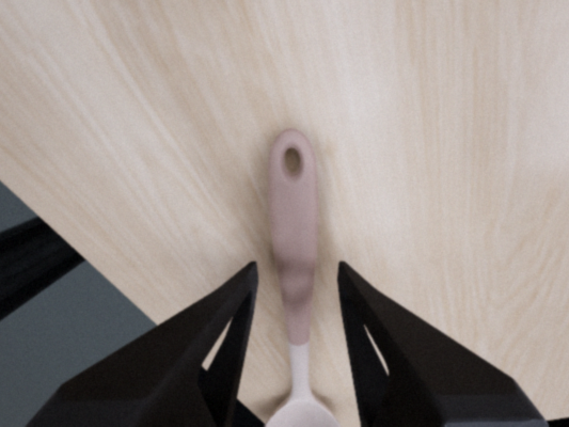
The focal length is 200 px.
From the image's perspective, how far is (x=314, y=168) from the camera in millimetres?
87

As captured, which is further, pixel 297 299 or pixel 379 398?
pixel 297 299

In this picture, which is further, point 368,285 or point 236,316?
point 236,316

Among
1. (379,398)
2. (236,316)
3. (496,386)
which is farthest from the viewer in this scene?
(236,316)

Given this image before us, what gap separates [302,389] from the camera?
0.160 metres

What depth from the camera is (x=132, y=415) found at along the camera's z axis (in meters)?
0.037

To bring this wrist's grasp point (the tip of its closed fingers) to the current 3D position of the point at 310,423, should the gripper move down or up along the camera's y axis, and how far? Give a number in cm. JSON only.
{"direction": "down", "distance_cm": 18.4}

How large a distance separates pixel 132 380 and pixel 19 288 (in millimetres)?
467

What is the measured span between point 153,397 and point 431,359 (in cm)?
5.7

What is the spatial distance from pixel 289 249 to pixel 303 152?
0.047 metres

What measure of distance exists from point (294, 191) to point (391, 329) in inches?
2.37

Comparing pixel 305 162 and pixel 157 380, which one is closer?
pixel 157 380

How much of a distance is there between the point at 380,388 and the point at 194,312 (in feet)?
0.245

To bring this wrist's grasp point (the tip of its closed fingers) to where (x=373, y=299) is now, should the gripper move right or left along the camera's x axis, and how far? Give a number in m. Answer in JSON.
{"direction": "right", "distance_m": 0.022}

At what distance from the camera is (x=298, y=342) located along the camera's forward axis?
0.429 ft

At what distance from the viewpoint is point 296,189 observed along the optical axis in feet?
0.290

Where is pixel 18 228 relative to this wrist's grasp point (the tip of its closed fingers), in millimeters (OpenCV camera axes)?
(-423, -7, 258)

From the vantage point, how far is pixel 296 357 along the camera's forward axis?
138mm

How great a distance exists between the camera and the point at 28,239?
365mm

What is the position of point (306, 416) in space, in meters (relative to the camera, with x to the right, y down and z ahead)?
(0.026, 0.210, 0.207)

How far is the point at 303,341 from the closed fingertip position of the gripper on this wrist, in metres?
0.054

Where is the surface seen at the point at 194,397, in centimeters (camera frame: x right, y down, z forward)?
(-2.2, 4.7, 5.4)

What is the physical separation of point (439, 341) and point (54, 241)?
551 mm

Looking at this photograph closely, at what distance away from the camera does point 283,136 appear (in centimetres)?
8.2

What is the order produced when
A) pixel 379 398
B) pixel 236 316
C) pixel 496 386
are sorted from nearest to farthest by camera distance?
pixel 496 386
pixel 379 398
pixel 236 316

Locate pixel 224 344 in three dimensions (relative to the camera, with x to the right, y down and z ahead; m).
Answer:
(-0.024, 0.056, 0.090)

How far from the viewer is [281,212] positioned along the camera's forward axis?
94 millimetres
